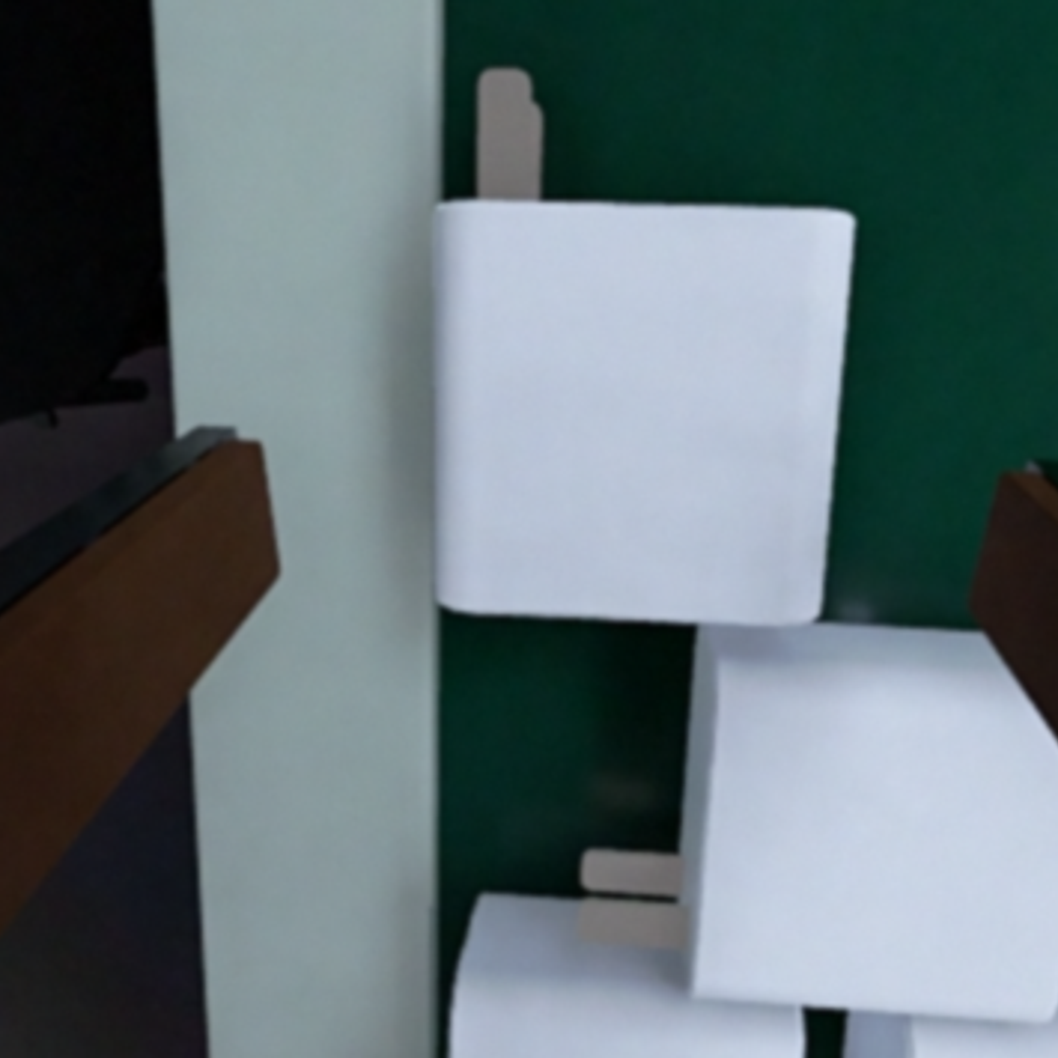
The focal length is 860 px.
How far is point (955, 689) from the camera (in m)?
0.109
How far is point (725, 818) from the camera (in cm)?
11.2
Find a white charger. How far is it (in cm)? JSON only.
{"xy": [695, 353], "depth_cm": 10.1}
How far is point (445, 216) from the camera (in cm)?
10.0
